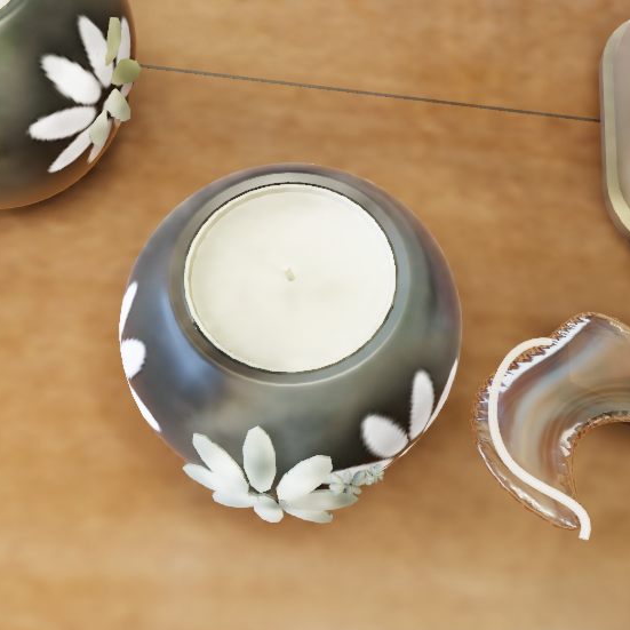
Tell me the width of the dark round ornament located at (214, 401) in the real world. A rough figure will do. 6 cm
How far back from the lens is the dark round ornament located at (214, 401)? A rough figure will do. 15 cm
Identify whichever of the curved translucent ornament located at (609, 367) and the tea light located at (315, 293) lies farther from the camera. the curved translucent ornament
